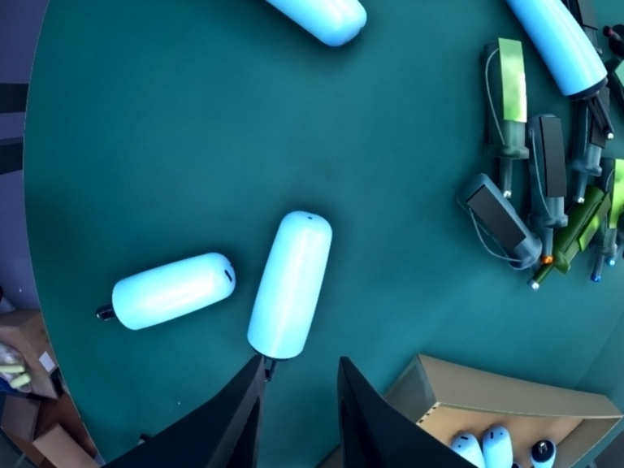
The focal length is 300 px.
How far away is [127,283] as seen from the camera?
186 millimetres

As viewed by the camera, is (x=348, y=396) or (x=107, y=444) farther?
(x=107, y=444)

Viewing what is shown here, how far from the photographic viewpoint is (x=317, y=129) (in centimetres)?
17.6

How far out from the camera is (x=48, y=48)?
0.15 meters

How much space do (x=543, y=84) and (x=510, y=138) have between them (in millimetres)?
71

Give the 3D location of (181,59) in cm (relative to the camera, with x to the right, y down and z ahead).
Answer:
(-8.5, -11.4, 16.2)

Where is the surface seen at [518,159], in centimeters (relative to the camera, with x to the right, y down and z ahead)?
(14.5, -5.2, 17.3)

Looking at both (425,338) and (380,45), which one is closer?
(380,45)

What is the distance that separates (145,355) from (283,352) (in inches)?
6.28

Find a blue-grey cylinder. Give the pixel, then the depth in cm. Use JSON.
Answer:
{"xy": [478, 206], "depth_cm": 16.1}

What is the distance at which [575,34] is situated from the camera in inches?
4.11

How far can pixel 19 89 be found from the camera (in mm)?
265

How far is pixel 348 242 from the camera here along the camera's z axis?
0.650 feet

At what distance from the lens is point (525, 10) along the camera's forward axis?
0.12m

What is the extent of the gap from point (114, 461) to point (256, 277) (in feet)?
0.57

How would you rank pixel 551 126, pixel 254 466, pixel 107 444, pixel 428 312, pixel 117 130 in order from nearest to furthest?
pixel 254 466 → pixel 551 126 → pixel 117 130 → pixel 428 312 → pixel 107 444

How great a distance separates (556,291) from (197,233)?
30.2 cm

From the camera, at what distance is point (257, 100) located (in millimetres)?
171
